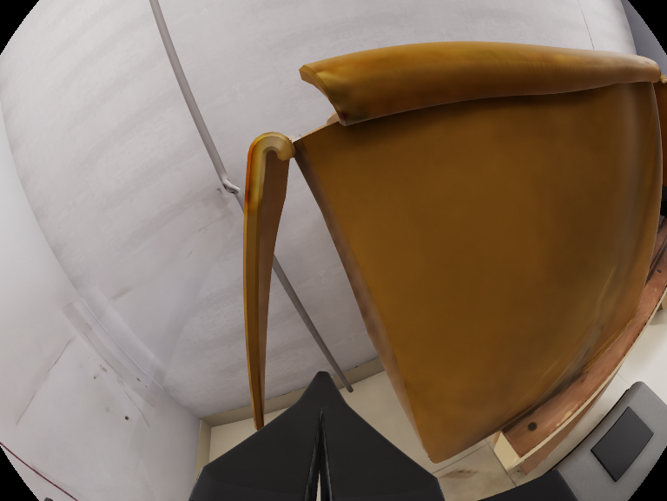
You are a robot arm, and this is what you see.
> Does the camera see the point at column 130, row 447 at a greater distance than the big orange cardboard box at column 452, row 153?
yep
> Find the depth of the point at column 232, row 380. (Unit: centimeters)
101.4
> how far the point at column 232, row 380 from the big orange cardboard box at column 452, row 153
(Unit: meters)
1.217
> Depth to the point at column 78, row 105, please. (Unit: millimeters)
480
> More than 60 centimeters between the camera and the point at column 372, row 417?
yep
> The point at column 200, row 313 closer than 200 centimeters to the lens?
yep
